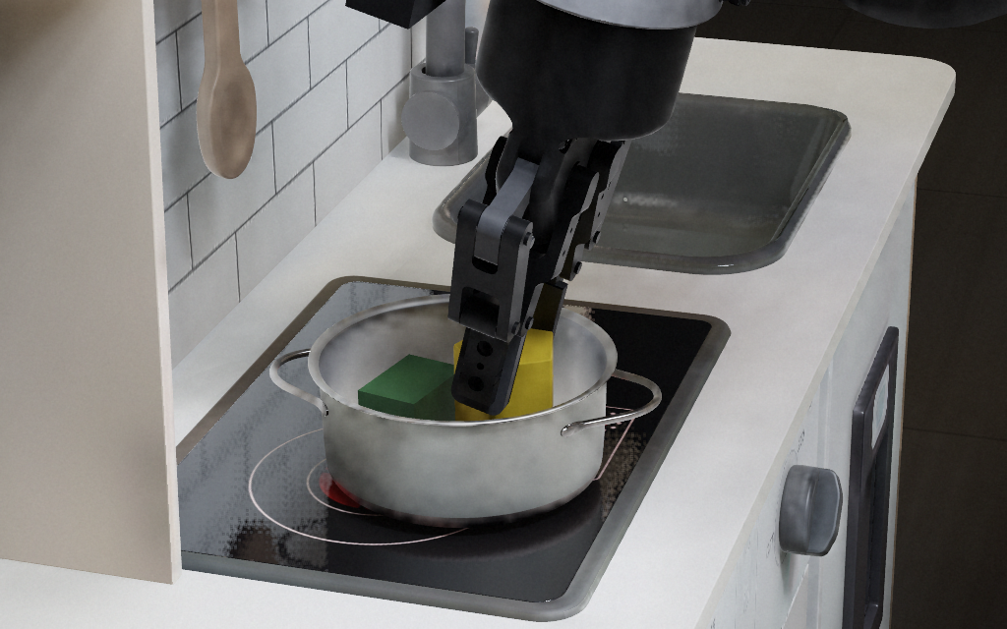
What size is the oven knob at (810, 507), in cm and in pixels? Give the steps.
True size ~ 3.9 cm
Opposite edges: (804, 555), (816, 467)
Size in the image = sqrt((816 - 804)**2 + (555 - 467)**2) = 89 px
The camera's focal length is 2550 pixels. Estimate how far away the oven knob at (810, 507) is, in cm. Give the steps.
Distance from the camera = focal length * true size / size in the image = 2550 * 3.9 / 89 = 111.7 cm
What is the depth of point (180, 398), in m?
1.102
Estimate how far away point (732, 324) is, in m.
1.166
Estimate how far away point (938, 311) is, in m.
2.543
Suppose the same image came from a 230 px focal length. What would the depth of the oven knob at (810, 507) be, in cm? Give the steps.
Distance from the camera = focal length * true size / size in the image = 230 * 3.9 / 89 = 10.1 cm
